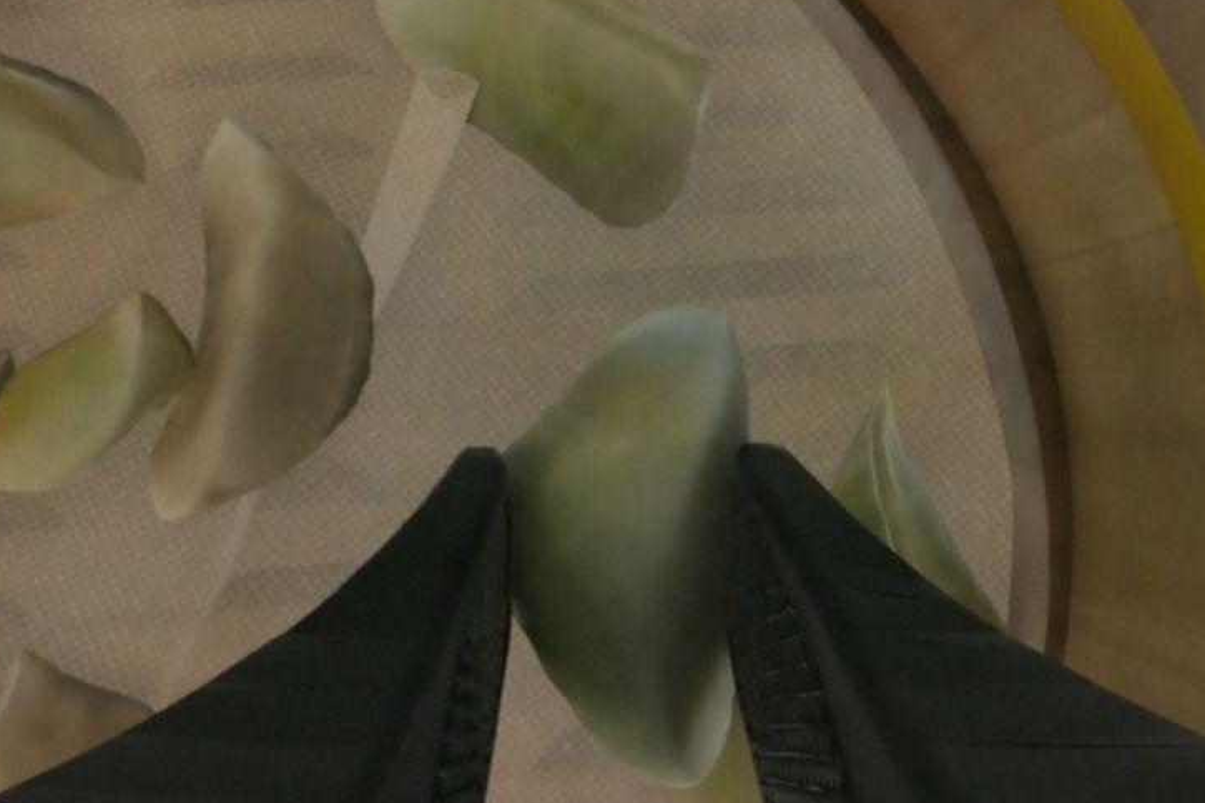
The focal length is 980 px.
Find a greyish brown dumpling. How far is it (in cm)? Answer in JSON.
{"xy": [220, 431], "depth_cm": 13.0}
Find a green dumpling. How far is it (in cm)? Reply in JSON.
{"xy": [629, 542], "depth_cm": 10.0}
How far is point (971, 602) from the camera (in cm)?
13.8
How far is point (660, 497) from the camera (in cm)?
10.1
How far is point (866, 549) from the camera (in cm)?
8.6
